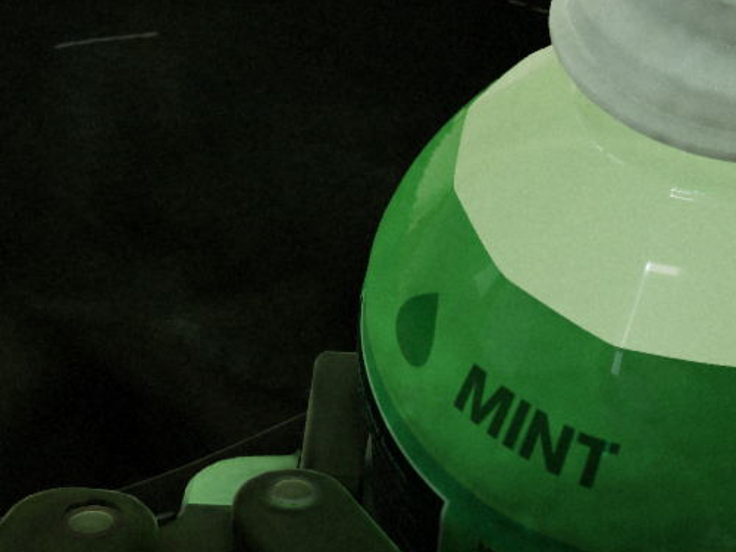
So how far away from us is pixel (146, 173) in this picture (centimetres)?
35.5
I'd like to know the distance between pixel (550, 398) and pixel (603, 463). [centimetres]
0.8
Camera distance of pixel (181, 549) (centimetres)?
11.9
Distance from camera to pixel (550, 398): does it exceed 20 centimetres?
No
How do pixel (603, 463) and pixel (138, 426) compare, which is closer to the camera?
pixel (603, 463)
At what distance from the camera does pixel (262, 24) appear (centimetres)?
31.2
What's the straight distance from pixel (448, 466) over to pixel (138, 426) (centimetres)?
42.4
